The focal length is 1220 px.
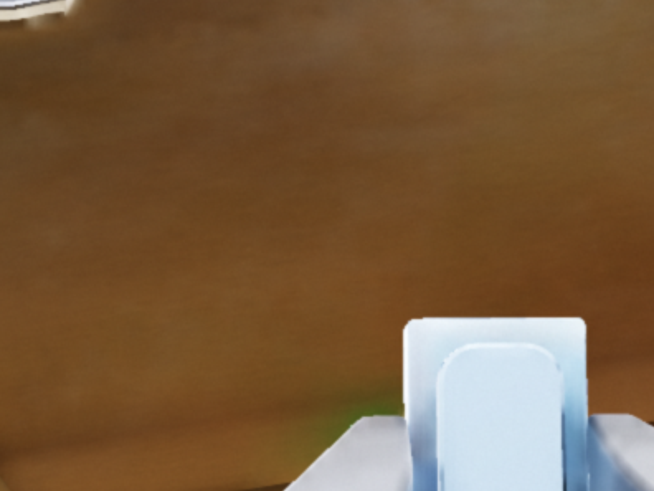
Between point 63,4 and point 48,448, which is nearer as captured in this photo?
point 63,4

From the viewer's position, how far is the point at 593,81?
16.4 cm

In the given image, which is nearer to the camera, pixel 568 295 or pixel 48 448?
pixel 568 295

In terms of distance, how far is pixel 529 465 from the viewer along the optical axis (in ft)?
0.33

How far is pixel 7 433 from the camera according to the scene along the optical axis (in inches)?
9.06

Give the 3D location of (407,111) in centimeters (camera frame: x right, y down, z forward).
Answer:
(1.1, -1.8, 16.4)

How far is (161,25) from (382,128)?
0.121 ft

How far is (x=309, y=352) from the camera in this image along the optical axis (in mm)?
222

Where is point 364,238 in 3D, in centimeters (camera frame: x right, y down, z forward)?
(0.6, -0.1, 19.1)

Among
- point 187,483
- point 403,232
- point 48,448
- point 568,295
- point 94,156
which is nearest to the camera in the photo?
point 94,156

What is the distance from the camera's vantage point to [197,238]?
184mm

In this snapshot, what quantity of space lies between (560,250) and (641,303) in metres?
0.03

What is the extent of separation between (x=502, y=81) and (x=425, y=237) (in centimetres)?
3.8

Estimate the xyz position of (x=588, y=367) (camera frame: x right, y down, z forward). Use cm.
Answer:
(5.3, 2.5, 24.6)

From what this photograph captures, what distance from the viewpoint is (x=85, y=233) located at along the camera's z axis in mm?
178

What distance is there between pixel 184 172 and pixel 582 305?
87 millimetres

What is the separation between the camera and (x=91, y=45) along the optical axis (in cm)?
14.4

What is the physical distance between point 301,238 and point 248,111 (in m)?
0.03

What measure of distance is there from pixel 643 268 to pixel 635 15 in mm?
70

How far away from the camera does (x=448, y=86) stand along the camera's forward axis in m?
0.16

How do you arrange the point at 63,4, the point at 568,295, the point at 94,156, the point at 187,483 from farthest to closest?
the point at 187,483, the point at 568,295, the point at 94,156, the point at 63,4

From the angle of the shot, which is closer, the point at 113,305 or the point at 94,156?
the point at 94,156

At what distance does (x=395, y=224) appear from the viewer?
0.618ft
